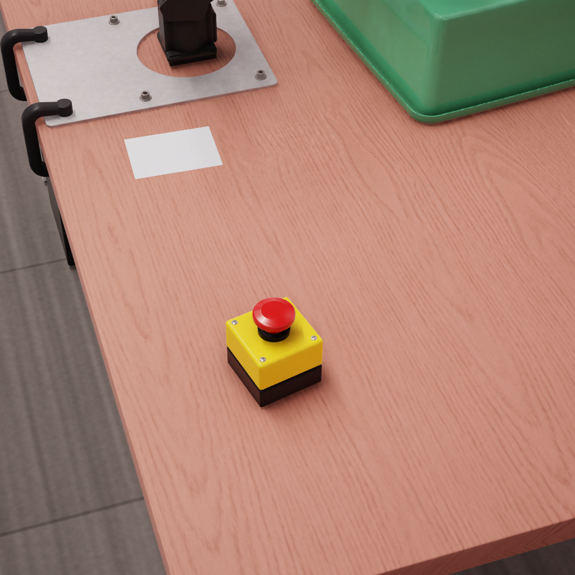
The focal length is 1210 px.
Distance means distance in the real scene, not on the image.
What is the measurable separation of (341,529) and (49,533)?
38.78 inches

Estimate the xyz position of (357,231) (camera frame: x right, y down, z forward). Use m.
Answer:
(0.076, -0.060, 1.312)

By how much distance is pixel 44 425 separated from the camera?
6.775 feet

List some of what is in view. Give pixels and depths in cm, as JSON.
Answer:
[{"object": "stop button", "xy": [279, 346], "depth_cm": 111.1}]

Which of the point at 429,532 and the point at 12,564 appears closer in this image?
the point at 429,532

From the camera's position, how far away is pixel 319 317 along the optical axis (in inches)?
47.98

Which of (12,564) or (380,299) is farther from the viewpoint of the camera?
(12,564)

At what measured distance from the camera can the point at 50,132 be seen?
1.436 meters

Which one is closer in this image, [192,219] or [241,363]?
[241,363]

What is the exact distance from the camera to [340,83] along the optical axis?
1.510m

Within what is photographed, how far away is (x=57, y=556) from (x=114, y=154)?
758 mm

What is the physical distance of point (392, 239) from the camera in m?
1.303

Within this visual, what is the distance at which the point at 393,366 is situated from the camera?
117.1 centimetres

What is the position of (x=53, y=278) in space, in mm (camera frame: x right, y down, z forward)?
(-448, -17, 2324)

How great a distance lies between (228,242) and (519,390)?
35.1cm

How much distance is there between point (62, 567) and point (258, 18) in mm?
883

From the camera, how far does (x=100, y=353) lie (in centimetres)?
218.5

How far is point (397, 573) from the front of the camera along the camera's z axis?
1.015 m
